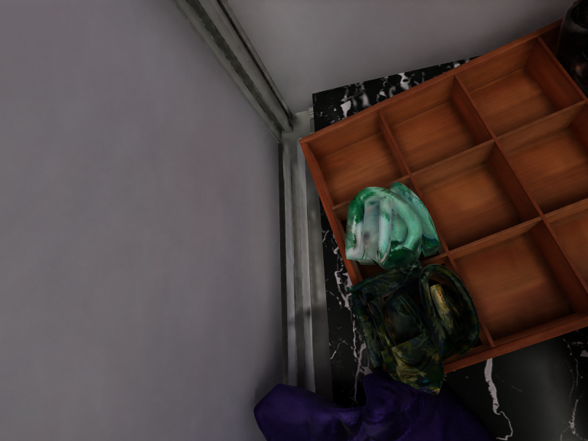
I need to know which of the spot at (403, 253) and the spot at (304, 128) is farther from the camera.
The spot at (304, 128), I'd say.
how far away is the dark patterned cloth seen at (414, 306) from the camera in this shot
Maybe 29.0 centimeters.
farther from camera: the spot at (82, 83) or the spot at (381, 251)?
That's the spot at (381, 251).
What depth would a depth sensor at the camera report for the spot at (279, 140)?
About 50.5 centimeters from the camera.
